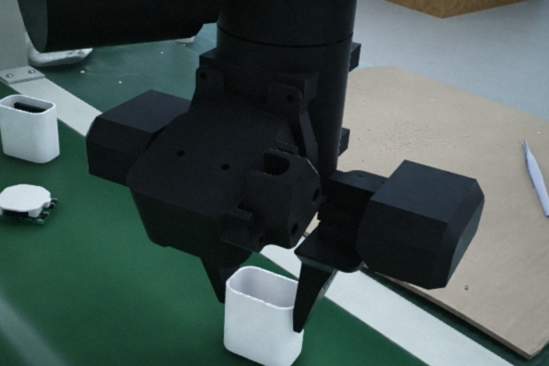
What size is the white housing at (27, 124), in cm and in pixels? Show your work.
True size ≈ 5.3 cm
Opposite edges: (25, 95), (31, 161)
Apparent size = √((31 - 25)² + (161 - 95)²) = 66 px
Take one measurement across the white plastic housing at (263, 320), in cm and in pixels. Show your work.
True size ≈ 5.1 cm
Opposite edges: (262, 364), (266, 270)
Apparent size = √((266 - 262)² + (364 - 270)²) = 94 px
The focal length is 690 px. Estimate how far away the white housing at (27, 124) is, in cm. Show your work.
Distance from the camera = focal length × true size / apparent size = 690 × 5.3 / 66 = 55.4 cm
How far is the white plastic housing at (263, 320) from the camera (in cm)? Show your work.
Distance from the camera = focal length × true size / apparent size = 690 × 5.1 / 94 = 37.4 cm
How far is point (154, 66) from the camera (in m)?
0.761
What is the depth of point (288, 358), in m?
0.376
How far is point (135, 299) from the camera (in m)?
0.422
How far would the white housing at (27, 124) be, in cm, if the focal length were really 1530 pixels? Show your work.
Distance from the camera = focal length × true size / apparent size = 1530 × 5.3 / 66 = 122.9 cm
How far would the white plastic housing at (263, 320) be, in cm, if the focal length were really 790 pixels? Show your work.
Distance from the camera = focal length × true size / apparent size = 790 × 5.1 / 94 = 42.9 cm
